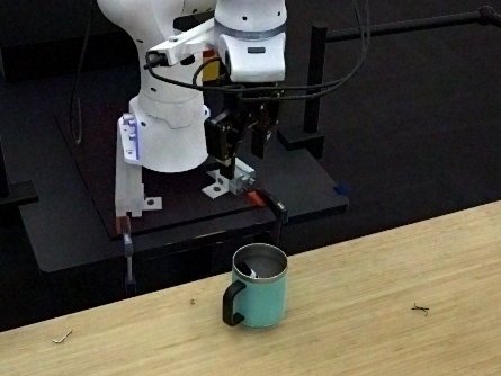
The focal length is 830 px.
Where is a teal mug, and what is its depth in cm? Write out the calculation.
Position in the image: (250, 297)
Endpoints: (251, 327), (258, 243)
Size in pixels = √((258 - 251)² + (327 - 243)²) = 84 px
True size ≈ 13.9 cm
Distance = focal length × true size / size in pixels = 830 × 13.9 / 84 = 137.3 cm
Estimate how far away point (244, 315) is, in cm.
136.2
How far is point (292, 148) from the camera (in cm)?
173.6
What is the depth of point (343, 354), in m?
1.34
